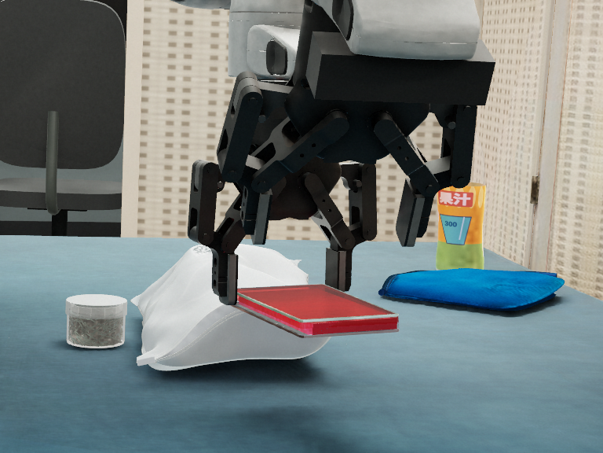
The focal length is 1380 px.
The blue cloth pouch seen at (495, 296) is at a depth of 1.47 m.
Comparing how far the small clear round container seen at (114, 337) and the spot at pixel (495, 1) are from the camera, the nearer is the small clear round container seen at (114, 337).
Of the two, the spot at pixel (471, 233) and the red box seen at (327, 331), the one nearest the camera is the red box seen at (327, 331).
